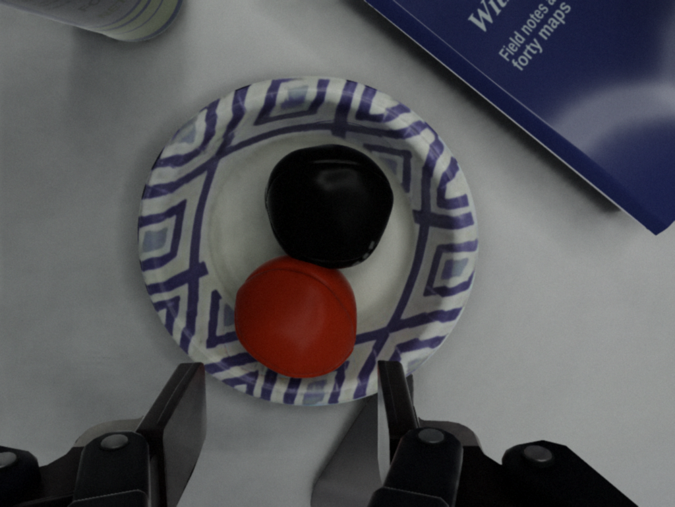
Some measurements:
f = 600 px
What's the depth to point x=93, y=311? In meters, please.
It's 0.313 meters away.
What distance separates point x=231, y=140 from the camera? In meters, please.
0.269 meters.
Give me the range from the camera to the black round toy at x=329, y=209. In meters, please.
Close to 0.246 meters.
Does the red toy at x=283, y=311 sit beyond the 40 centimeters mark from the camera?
nope
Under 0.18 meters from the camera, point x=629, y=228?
nope
